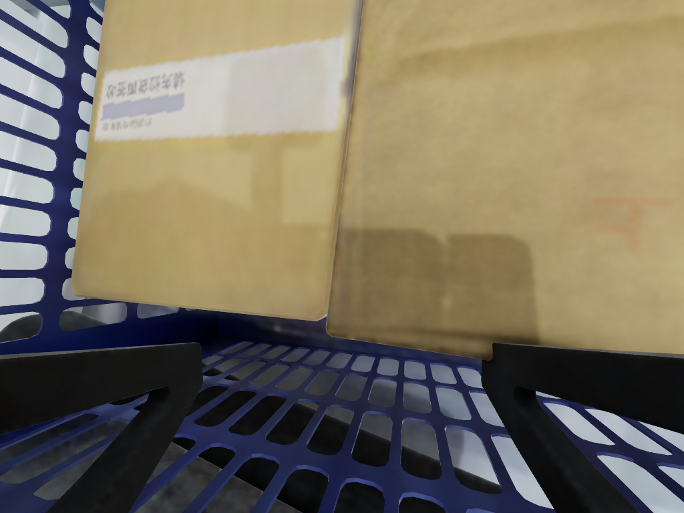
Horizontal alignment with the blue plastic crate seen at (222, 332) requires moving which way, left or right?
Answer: Left.
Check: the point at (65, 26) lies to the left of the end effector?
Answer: Yes.
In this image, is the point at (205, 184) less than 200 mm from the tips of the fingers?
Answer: Yes.
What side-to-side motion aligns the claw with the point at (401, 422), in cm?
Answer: 3.2 cm right.
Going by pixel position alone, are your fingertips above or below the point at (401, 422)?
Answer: Above.
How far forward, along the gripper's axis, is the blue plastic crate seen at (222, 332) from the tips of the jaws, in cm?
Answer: 19.8 cm.
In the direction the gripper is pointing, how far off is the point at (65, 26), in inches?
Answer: 3.7 in.
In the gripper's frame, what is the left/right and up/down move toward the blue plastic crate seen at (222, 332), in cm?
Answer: 13.6 cm left and 7.0 cm down.
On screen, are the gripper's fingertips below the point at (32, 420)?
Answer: No.
